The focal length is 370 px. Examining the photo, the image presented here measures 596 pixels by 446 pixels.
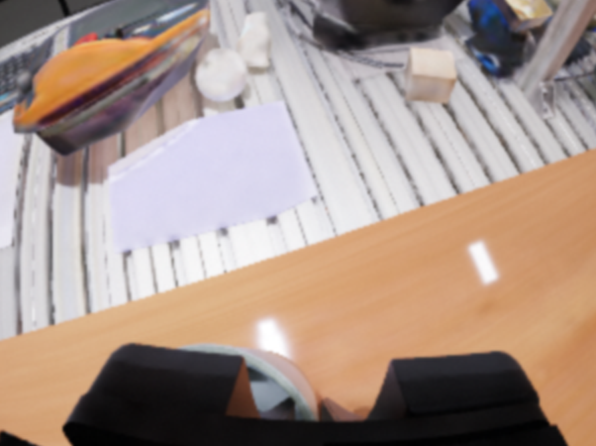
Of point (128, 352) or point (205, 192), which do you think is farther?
point (205, 192)

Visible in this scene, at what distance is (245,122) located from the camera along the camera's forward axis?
1.179ft

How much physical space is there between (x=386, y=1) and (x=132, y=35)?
294mm

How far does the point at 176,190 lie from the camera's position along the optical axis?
0.327 meters

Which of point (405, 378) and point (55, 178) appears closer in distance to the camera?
point (405, 378)

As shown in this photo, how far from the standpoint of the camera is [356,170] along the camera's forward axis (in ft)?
1.158

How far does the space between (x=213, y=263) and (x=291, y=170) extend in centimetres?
11.1

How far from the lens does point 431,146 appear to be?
1.200 ft

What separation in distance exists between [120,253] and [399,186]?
26.4 centimetres

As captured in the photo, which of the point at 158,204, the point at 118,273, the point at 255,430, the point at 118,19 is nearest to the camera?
the point at 255,430

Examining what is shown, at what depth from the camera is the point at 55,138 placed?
0.289 meters

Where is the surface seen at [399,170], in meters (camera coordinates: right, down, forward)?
(0.101, -0.052, 0.353)

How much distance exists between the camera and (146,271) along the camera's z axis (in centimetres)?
29.8

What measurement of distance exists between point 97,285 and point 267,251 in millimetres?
158

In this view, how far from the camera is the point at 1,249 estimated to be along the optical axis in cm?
30.4

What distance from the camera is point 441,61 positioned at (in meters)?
0.349

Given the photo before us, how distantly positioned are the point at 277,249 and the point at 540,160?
307mm

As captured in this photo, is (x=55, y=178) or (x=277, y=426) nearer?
(x=277, y=426)

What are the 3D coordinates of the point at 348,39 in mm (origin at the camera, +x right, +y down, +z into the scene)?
(59, -220, 398)

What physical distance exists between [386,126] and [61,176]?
35.3 cm

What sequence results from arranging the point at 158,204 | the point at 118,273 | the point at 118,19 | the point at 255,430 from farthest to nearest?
the point at 118,19
the point at 158,204
the point at 118,273
the point at 255,430

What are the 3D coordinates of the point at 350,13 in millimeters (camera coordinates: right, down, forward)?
(63, -258, 395)

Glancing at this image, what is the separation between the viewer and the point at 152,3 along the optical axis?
1.172ft
